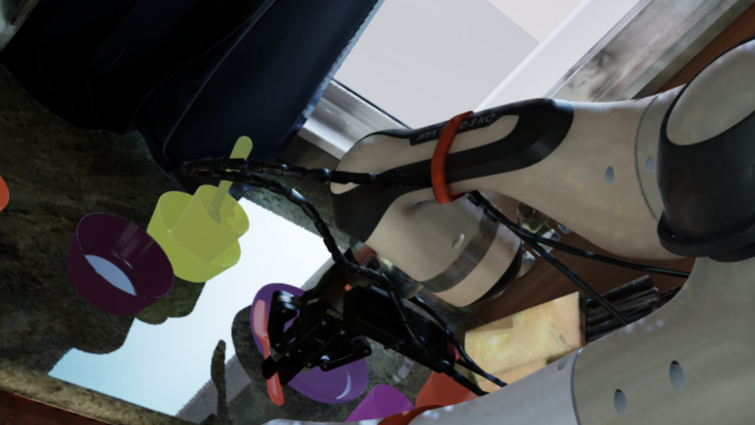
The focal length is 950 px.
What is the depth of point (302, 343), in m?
0.993
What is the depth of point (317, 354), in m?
1.014
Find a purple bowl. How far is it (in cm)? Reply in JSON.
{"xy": [129, 274], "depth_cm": 106.5}
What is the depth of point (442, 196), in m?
0.705
